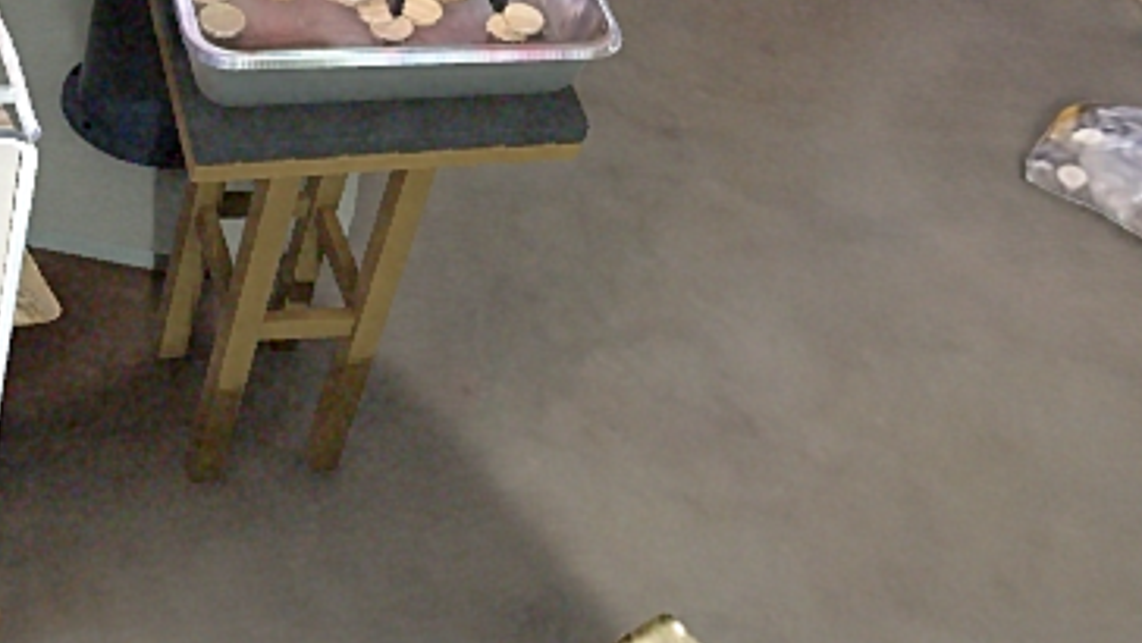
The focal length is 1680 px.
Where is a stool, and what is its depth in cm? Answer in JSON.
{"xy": [396, 127], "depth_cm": 130.2}
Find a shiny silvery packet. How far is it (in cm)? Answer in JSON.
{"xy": [1124, 145], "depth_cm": 266.6}
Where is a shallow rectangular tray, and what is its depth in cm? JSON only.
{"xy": [330, 64], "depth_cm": 123.0}
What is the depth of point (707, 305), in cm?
213.6
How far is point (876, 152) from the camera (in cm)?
257.1
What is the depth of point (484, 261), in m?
2.05
